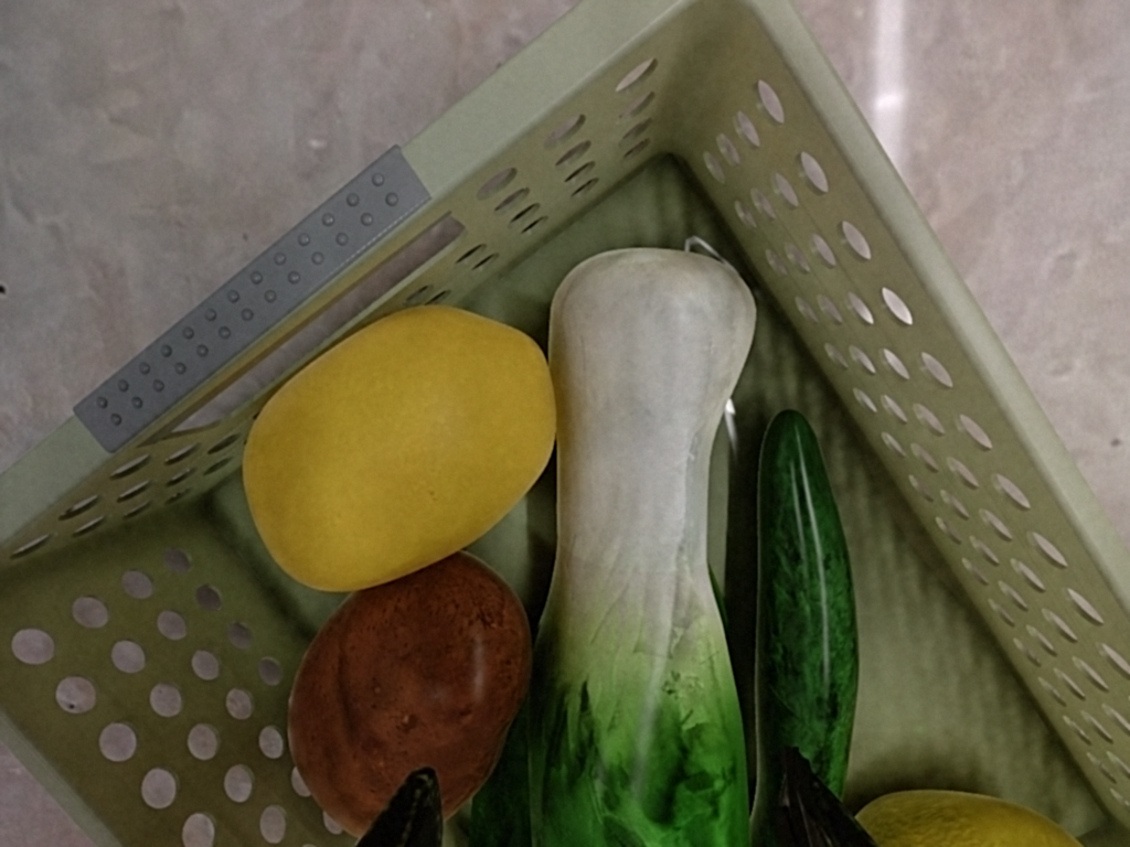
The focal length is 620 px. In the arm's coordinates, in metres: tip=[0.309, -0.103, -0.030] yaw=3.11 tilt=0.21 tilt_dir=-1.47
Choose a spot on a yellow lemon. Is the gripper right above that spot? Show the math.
Yellow lemon: at (395, 483)
Spot straight below the gripper: (608, 590)
Offset right in the picture: about -0.043 m
Offset up in the picture: about 0.038 m
Picture right, in the arm's axes = (cos(yaw), sin(yaw)) = (cos(3.11), sin(3.11)) = (-1.000, 0.032)
Picture up, in the arm's axes = (-sin(yaw), cos(yaw)) = (-0.032, -1.000)
Move = offset right * picture right + offset up * picture up = -0.043 * (-1.000, 0.032) + 0.038 * (-0.032, -1.000) = (0.042, -0.039) m
Goal = tip + move = (0.309, -0.103) + (0.042, -0.039) = (0.351, -0.142) m
Length of the move = sqrt(0.042^2 + (-0.039)^2) = 0.057 m
Lined up (within 0.02 m)? 0.057 >= 0.02, so no
